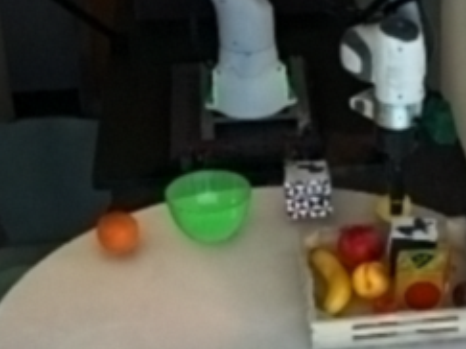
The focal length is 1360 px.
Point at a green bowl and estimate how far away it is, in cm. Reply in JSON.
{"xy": [208, 208], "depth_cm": 249.7}
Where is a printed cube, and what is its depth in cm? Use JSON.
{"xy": [303, 179], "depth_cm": 246.6}
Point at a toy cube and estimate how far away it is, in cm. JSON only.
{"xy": [415, 286], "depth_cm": 220.7}
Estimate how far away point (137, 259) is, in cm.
238.0
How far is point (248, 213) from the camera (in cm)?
251.8
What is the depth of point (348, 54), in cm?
237.5
